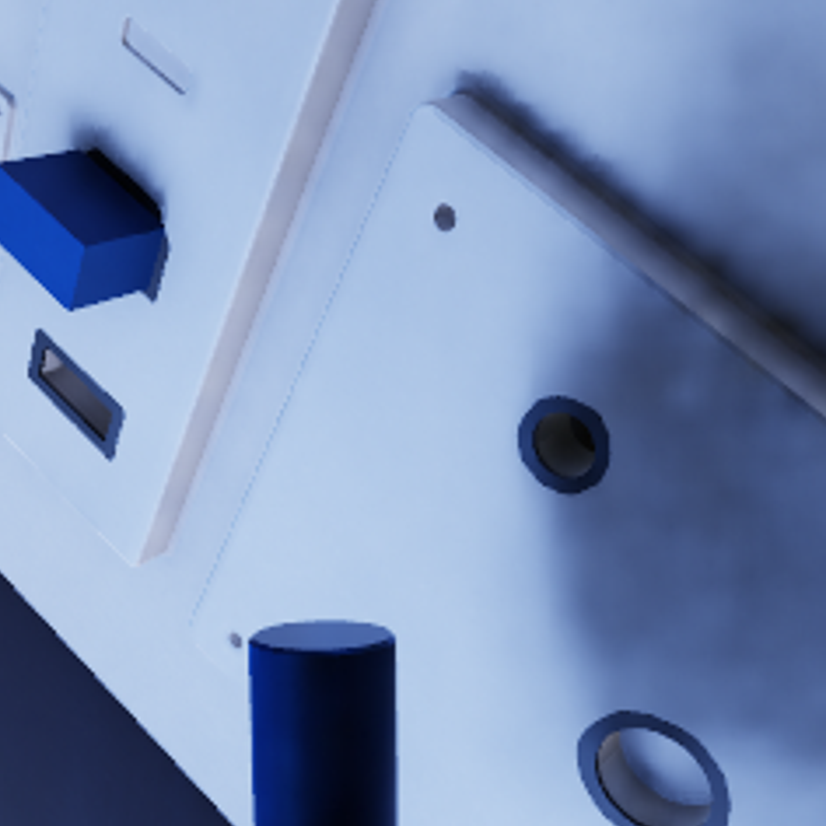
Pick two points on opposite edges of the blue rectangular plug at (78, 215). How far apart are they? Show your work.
Actual size ~ 2.0 cm
Edges: (28, 269), (114, 178)
Apparent size = sqrt((114 - 28)**2 + (269 - 178)**2) = 125 px
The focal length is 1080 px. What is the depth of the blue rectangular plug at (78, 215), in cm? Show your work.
Distance = focal length * actual size / apparent size = 1080 * 2.0 / 125 = 17.3 cm
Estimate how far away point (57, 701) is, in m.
0.28
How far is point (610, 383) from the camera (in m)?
0.13
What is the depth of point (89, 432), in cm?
19.9
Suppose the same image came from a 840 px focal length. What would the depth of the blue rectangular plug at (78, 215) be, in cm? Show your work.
Distance = focal length * actual size / apparent size = 840 * 2.0 / 125 = 13.4 cm
